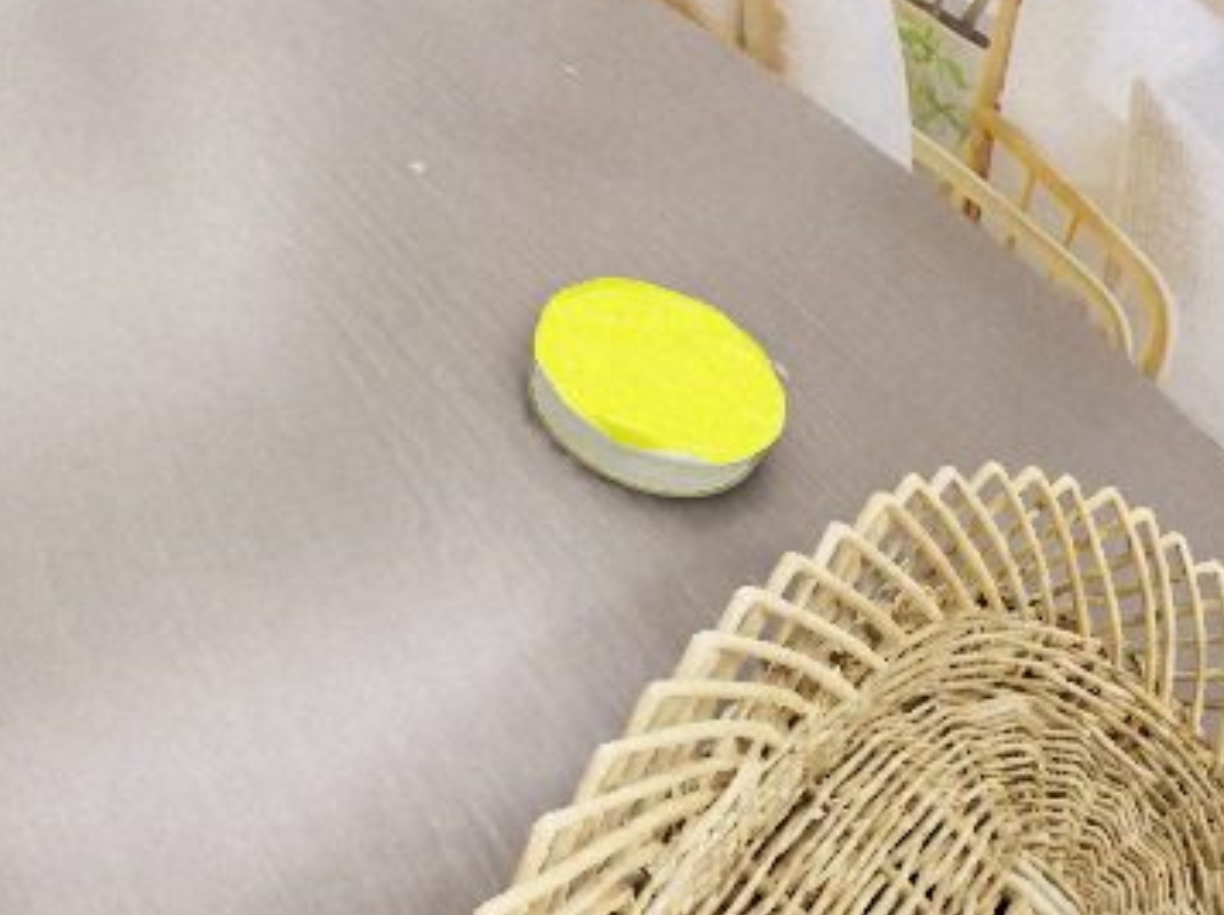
Query: From this photo, how wide is the round yellow container at (642, 385), in millimetres? Leave out the unit.
Result: 85
